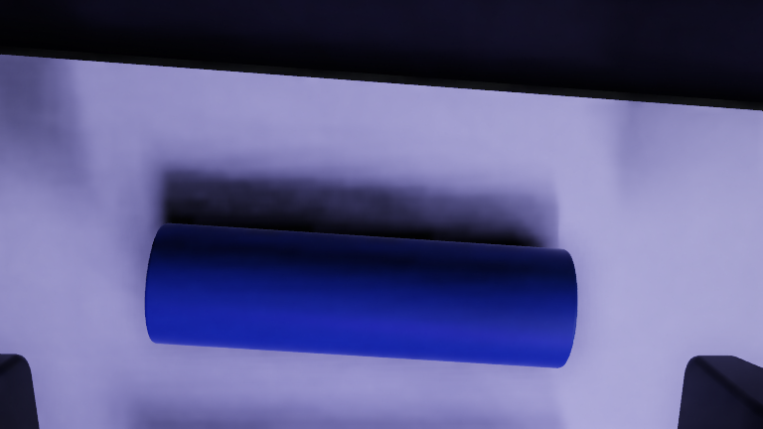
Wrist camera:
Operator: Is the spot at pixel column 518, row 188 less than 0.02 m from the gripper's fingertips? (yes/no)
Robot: no
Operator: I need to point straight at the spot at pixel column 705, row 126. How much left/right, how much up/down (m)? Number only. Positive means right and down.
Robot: (0.042, -0.022)
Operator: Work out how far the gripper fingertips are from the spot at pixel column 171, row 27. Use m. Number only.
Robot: 0.054
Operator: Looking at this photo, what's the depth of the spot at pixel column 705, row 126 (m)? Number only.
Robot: 0.103
